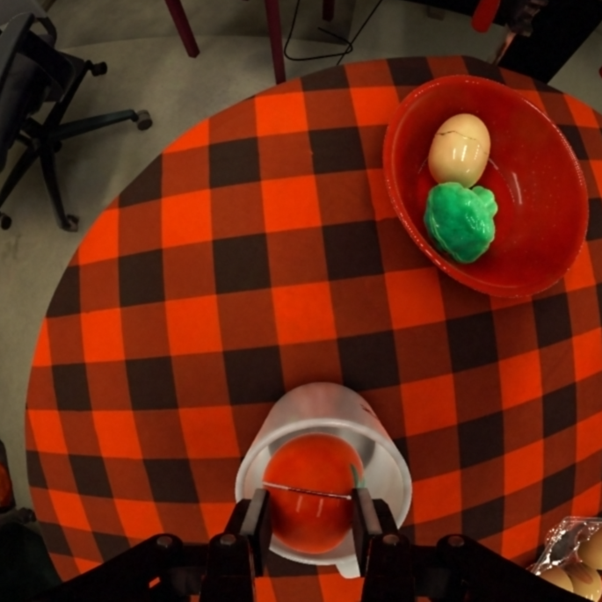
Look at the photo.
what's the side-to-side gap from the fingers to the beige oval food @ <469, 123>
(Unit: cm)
right 11.3 cm
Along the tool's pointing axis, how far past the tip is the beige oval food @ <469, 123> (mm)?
67 mm
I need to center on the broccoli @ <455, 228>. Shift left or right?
right
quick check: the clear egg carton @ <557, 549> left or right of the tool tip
right
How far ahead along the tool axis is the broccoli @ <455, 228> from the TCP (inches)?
2.7 in
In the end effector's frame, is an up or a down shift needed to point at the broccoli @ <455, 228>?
up
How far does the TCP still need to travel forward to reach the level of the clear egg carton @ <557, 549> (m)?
0.093 m
